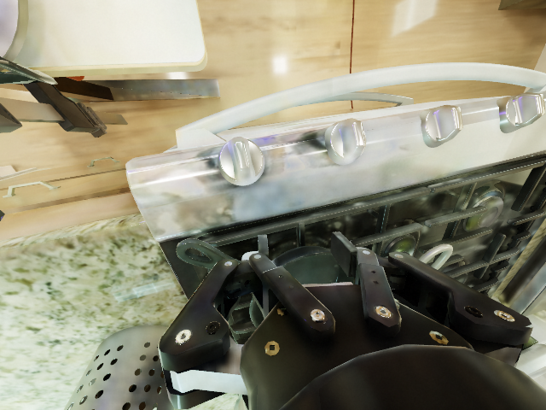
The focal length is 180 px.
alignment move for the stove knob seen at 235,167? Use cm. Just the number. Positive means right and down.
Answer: -6.0, -6.7
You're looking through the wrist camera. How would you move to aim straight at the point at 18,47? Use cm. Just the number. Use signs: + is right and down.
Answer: -22.4, -16.1
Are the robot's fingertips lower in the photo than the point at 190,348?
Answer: no
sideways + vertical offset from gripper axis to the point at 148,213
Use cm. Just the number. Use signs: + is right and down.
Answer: -15.1, -2.1
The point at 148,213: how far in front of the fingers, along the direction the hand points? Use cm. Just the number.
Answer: 3.1
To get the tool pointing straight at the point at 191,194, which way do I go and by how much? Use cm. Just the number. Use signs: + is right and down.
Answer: -10.8, -4.0
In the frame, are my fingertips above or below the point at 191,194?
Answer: below
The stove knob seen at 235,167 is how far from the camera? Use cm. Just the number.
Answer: 18.0
